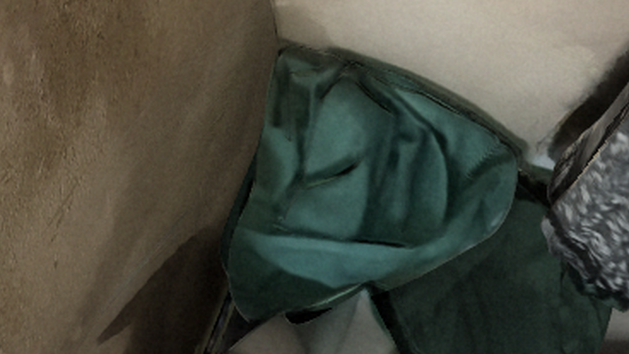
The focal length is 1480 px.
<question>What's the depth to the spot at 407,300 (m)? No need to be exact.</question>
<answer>About 1.4 m.</answer>
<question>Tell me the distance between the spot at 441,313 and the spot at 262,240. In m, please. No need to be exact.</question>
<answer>Roughly 0.2 m in a straight line.</answer>
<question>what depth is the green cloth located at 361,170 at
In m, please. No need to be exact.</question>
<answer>About 1.3 m from the camera.</answer>
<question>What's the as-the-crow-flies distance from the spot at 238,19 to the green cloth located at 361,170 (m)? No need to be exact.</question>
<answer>0.2 m or so.</answer>
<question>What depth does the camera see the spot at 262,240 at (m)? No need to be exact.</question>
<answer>About 1.3 m from the camera.</answer>
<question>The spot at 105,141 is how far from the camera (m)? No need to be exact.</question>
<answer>1.0 m from the camera.</answer>
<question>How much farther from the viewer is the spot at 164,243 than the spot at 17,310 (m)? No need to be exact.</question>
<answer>That's about 0.3 m.</answer>
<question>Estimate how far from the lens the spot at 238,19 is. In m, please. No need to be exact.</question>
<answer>About 1.2 m from the camera.</answer>
